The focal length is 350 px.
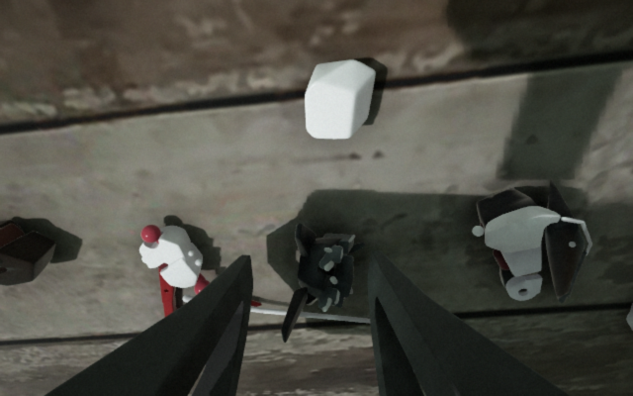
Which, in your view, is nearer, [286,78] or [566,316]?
[286,78]

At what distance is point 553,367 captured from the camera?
159mm

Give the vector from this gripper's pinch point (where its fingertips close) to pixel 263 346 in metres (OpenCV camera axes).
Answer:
(-0.022, 0.044, 0.041)

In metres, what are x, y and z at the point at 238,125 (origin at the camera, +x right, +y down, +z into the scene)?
(-0.023, -0.022, 0.102)

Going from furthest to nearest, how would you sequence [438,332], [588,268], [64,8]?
[588,268] > [64,8] > [438,332]

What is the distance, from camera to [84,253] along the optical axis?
13.0cm

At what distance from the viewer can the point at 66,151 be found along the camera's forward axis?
108mm

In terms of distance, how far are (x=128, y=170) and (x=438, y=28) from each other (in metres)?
0.101

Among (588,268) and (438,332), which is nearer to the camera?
(438,332)

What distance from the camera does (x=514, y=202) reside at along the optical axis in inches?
4.07

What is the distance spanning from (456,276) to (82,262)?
143mm

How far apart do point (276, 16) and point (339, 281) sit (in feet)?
0.265

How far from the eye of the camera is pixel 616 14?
8.5 centimetres

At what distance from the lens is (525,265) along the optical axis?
0.109 metres

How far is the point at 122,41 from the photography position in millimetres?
91

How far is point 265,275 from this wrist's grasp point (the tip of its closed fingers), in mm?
26

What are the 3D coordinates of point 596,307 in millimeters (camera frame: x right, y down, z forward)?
(112, 44, 138)

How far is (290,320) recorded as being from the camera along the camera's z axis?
10.2 cm

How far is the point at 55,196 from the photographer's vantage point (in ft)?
0.383

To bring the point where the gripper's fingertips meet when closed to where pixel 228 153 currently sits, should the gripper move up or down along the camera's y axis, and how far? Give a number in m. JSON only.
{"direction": "up", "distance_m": 0.037}

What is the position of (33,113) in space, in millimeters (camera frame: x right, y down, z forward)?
(-84, -25, 102)

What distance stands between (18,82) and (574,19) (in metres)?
0.149

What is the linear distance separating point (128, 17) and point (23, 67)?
0.035 meters

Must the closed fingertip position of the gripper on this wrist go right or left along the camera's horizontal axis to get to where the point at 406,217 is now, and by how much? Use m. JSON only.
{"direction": "right", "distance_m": 0.033}

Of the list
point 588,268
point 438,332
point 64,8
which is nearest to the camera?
point 438,332

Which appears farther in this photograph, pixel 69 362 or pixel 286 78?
pixel 69 362

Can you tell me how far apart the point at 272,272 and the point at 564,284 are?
0.337 feet
